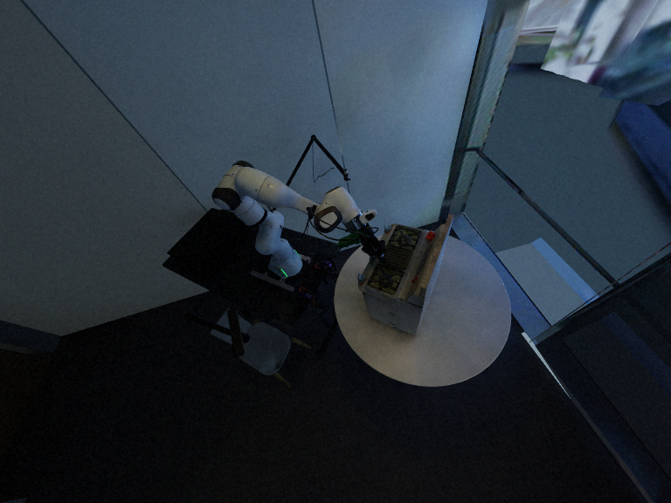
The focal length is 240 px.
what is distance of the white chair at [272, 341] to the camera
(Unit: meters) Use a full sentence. The estimated depth of the white chair at [272, 341] from the camera is 2.00 metres.
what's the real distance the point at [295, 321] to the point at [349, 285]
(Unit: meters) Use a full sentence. The vector from the point at [295, 321] to the point at [349, 285] has a length of 0.37 metres.
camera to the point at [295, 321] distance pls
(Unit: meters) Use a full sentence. The point at [295, 321] lies at roughly 1.37 metres from the camera.
